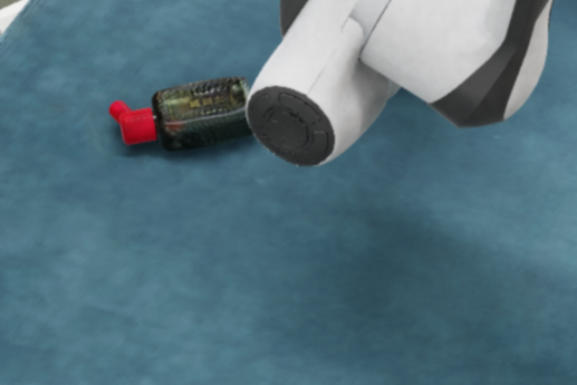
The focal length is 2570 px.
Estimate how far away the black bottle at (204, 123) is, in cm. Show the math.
Actual size: about 5.4 cm
Edge pixels: (197, 81), (209, 147)
Size in the image = sqrt((209 - 197)^2 + (147 - 81)^2) = 67 px
Depth = focal length * actual size / size in the image = 2570 * 5.4 / 67 = 207.1 cm
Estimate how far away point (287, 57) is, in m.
1.796
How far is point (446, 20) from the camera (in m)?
1.766
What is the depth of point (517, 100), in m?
1.788
